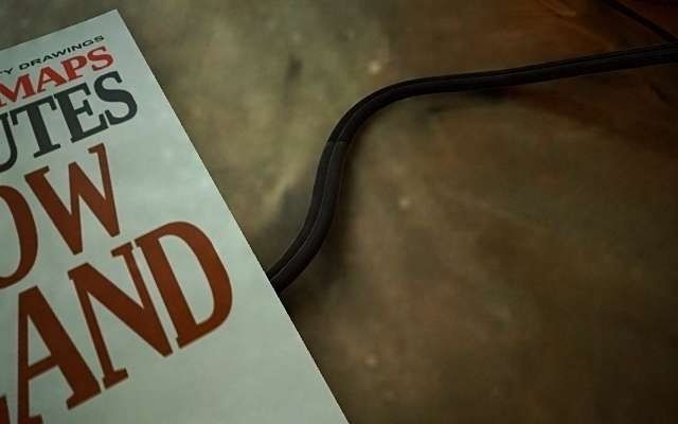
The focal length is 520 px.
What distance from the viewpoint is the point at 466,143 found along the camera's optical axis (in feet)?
0.429

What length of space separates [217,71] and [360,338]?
82 millimetres

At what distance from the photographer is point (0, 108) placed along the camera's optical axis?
0.346 feet

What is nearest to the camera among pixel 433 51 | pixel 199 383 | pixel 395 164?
pixel 199 383

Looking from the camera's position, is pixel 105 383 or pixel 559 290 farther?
pixel 559 290

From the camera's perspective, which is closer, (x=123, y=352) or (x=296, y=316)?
(x=123, y=352)

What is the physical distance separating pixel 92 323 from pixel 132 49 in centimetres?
6.3

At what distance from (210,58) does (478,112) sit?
0.242 feet

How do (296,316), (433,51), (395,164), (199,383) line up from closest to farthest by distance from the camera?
(199,383)
(296,316)
(395,164)
(433,51)

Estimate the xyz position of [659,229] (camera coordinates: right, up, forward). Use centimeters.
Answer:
(7.4, -0.4, 12.0)

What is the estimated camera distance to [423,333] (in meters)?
0.104

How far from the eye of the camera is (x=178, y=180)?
3.69 inches

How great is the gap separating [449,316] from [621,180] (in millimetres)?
58

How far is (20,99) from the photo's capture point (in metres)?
0.107

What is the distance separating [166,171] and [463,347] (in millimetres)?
66

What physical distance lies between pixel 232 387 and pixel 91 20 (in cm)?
9.3

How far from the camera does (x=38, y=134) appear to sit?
10.1 cm

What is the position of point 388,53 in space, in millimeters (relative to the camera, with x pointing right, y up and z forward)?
(14, 45, 147)

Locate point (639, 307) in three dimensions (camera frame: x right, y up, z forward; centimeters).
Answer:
(6.3, -2.0, 10.9)

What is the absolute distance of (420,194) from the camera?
12.2cm

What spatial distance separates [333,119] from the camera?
13.3cm

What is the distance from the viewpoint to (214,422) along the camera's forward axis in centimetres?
7.1

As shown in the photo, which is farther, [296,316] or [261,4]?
[261,4]
